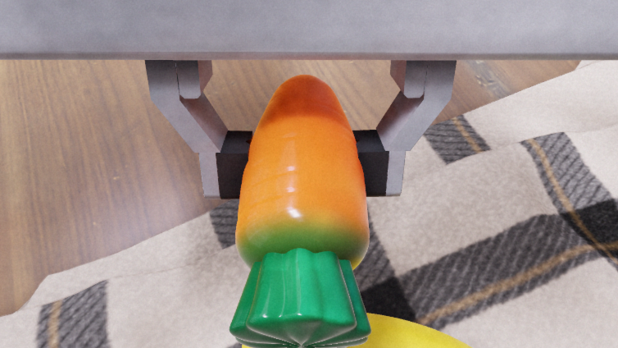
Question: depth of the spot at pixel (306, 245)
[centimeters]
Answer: About 11.7 centimeters

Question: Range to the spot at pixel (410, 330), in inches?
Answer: About 8.6 inches

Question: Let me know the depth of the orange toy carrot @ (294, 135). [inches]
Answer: About 5.1 inches

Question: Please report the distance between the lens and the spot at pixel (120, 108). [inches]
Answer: About 13.4 inches

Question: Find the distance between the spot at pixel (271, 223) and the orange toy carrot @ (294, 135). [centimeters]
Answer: About 2.8 centimeters

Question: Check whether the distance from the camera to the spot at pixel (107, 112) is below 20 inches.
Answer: Yes

